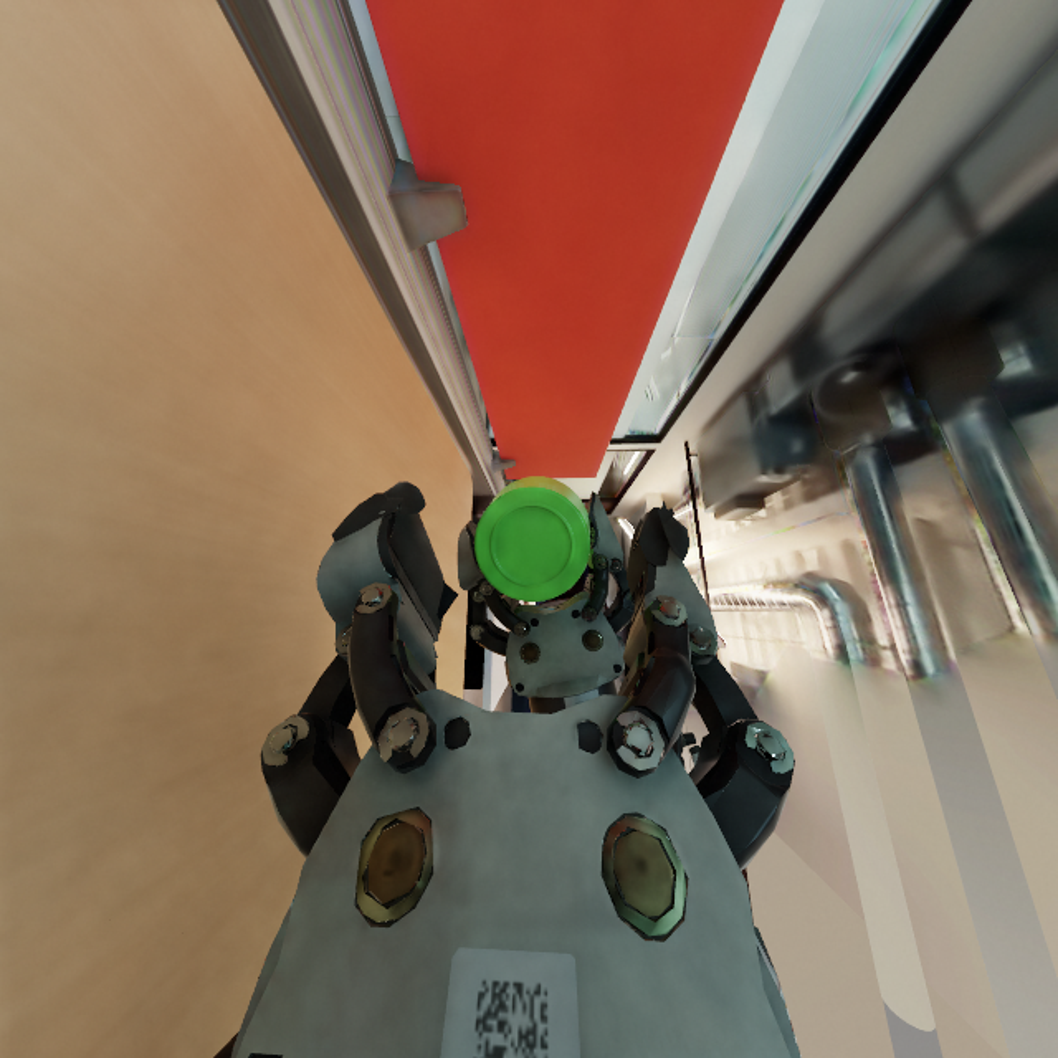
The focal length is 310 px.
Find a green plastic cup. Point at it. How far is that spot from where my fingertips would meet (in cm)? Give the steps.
Where the fingertips would meet: at (534, 513), depth: about 13.0 cm
Green plastic cup: at (514, 539), depth: about 13.9 cm
Forward = object depth - fingertip depth = 13.9 - 13.0 = 0.9 cm
Right of the fingertips: about -0.8 cm
Down from the fingertips: about 1.1 cm
Straight-line distance = sqrt(forward^2 + right^2 + down^2) = sqrt(0.9^2 + (-0.8)^2 + 1.1^2) = 1.6 cm
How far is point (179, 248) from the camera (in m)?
0.17
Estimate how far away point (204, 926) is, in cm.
17.8
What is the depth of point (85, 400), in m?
0.13
